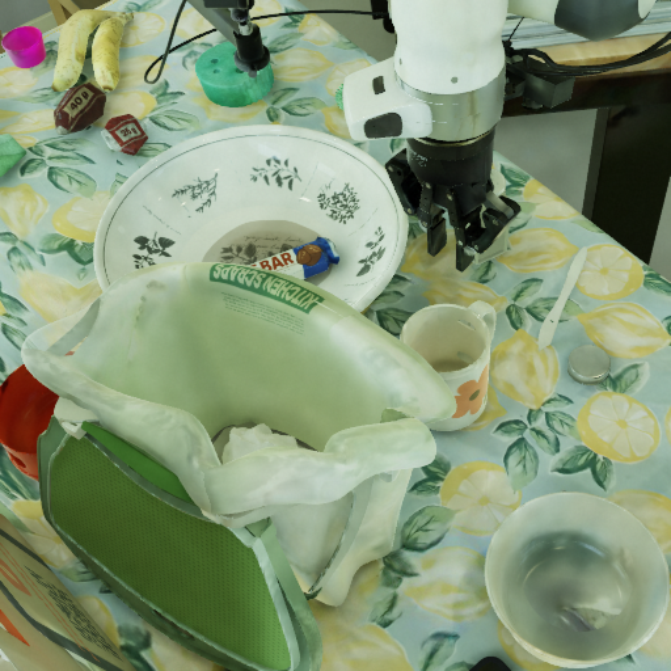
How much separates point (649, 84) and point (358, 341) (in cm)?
75.9

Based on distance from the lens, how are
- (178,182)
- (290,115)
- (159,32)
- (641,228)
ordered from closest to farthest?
1. (178,182)
2. (290,115)
3. (159,32)
4. (641,228)

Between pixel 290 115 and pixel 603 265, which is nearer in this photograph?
pixel 603 265

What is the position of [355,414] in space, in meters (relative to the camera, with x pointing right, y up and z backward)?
(0.017, -0.068, -0.835)

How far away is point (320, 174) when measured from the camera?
44.52 inches

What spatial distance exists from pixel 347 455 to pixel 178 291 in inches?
10.06

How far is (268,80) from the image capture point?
1.28m

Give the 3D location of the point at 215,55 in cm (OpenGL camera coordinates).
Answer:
(-15.8, 36.8, -128.1)

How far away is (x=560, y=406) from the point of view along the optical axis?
953mm

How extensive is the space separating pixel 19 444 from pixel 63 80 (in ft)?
1.84

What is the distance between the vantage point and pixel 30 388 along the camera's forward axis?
3.239 ft

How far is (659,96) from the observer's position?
1327mm

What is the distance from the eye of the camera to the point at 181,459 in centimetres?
67.8

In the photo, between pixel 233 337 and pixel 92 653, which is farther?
pixel 233 337

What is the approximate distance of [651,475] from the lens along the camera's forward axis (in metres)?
0.90

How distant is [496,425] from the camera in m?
0.95

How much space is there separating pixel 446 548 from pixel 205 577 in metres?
0.24

